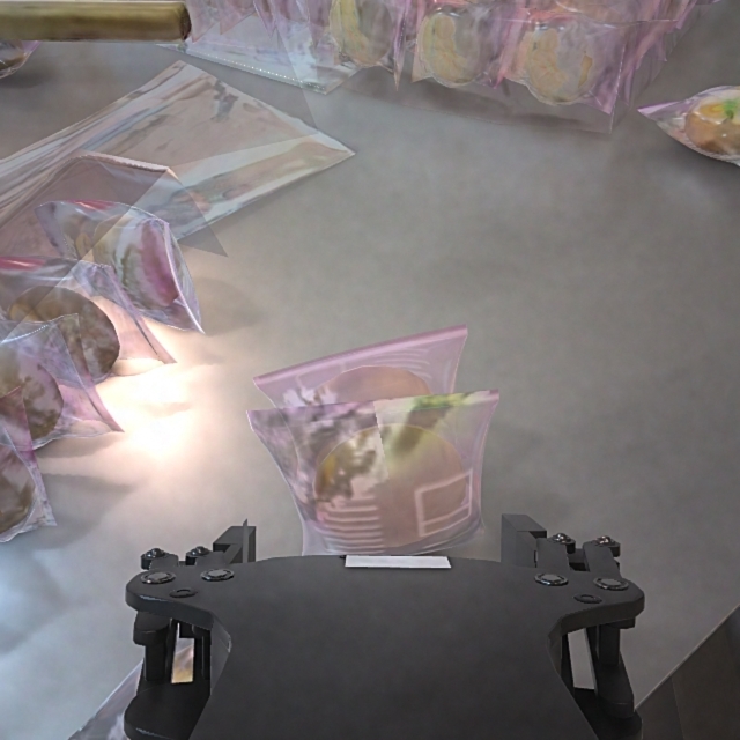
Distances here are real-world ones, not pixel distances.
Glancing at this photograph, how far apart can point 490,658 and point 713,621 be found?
17.3cm

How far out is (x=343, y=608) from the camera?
10.1 centimetres

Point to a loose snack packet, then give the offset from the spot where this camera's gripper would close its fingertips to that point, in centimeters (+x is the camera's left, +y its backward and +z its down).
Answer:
[682,119], offset (-19.4, -22.1, -20.7)

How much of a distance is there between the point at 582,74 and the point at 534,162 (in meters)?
0.060

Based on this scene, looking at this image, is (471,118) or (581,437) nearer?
(581,437)

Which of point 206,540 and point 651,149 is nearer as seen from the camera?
point 206,540

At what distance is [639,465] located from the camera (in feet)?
0.857

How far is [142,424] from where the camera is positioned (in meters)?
0.302

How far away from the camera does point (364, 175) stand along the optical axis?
437 mm

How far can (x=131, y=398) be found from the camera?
1.031 ft

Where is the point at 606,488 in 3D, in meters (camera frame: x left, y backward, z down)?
(-0.094, -0.255, 0.047)

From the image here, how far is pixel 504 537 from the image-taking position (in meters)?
0.180

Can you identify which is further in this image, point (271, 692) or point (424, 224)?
point (424, 224)

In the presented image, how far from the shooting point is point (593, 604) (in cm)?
10.5

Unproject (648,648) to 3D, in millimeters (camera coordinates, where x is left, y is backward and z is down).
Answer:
(-92, -213, 92)

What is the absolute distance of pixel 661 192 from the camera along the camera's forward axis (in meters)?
0.390

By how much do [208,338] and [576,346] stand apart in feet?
0.610

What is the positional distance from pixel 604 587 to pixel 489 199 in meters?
0.326
